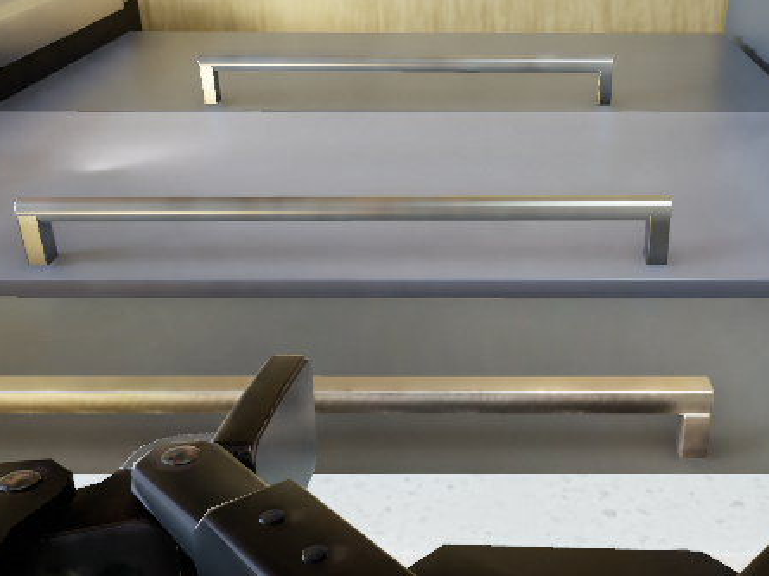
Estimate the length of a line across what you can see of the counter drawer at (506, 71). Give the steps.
True size ≈ 65.8 cm
Opposite edges: (57, 71), (765, 71)
Size in the image = 765 - 57 = 708 px
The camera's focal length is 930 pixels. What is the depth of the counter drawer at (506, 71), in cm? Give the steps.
Depth = focal length * true size / size in the image = 930 * 65.8 / 708 = 86.4 cm
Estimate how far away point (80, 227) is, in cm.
52.5
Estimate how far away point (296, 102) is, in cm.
76.3
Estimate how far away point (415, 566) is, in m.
0.100
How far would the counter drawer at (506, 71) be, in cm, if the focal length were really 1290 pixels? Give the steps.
Depth = focal length * true size / size in the image = 1290 * 65.8 / 708 = 119.9 cm
